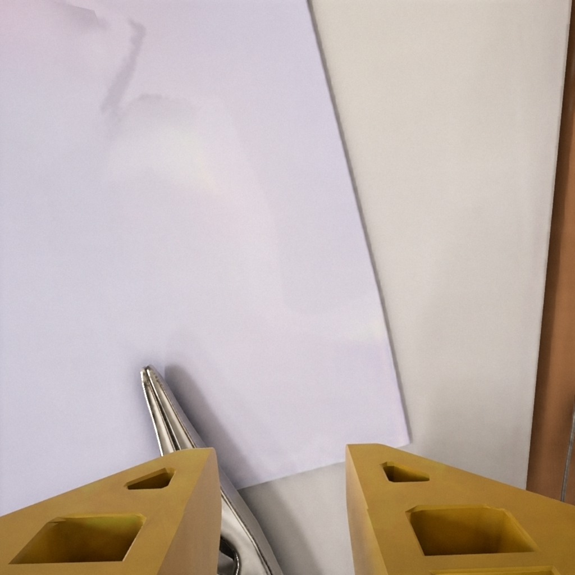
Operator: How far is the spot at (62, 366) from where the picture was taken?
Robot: Estimated at 14.4 centimeters.
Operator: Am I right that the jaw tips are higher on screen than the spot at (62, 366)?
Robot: No.
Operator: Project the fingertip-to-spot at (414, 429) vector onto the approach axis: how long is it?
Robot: I'd say 4.2 centimeters.
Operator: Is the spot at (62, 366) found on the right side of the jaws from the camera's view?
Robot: no
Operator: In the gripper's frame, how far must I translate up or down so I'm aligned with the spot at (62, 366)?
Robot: It's 1.4 centimeters down in the gripper's frame.
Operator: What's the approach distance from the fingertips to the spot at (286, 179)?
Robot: Still 5.8 centimeters.
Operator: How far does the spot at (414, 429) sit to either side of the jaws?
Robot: 3.0 centimeters right, roughly.
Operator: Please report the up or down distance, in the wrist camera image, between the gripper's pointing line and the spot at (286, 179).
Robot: Looks like 2.4 centimeters up.
